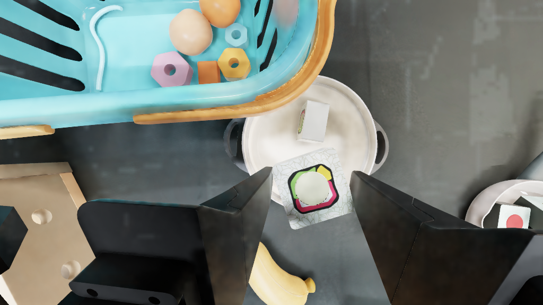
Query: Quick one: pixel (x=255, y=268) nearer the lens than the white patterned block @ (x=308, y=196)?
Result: No
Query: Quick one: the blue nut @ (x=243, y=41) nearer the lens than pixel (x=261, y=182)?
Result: No
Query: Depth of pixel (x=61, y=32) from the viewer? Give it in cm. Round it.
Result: Somewhere near 19cm.
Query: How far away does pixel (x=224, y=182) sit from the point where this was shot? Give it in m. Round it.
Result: Its depth is about 0.22m.
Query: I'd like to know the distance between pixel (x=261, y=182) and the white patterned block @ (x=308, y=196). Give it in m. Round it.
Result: It comes to 0.03m.
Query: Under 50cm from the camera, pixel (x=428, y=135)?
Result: Yes
